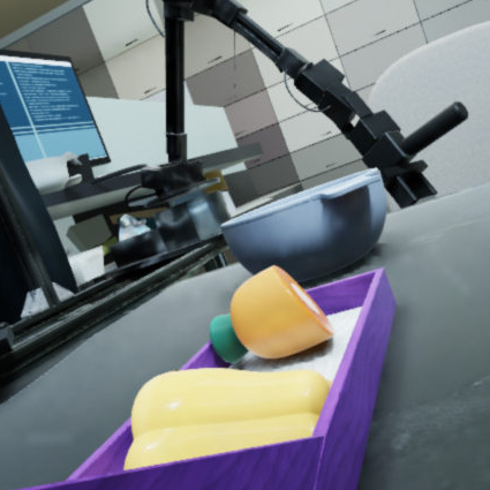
For the orange toy food at (273, 322), is its width over 7 centimeters? (Y/N)

N

What distance is the bowl at (306, 219) from the camera at in cm? Leave out the unit.

30.8

